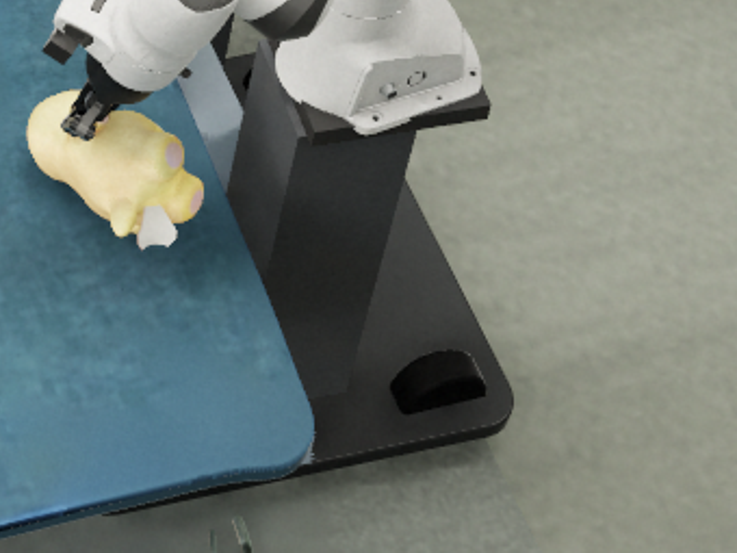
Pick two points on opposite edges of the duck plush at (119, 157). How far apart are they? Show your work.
Actual size ≈ 10.8 cm
Opposite edges: (83, 199), (151, 121)
Size in the image = sqrt((151 - 83)^2 + (199 - 121)^2) = 103 px
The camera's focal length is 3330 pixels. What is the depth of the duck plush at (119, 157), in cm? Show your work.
Distance from the camera = focal length * actual size / size in the image = 3330 * 10.8 / 103 = 349.2 cm
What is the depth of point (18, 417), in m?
3.24
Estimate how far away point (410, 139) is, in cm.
360.7
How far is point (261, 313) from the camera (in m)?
3.37
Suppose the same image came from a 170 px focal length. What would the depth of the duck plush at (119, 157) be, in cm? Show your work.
Distance from the camera = focal length * actual size / size in the image = 170 * 10.8 / 103 = 17.8 cm
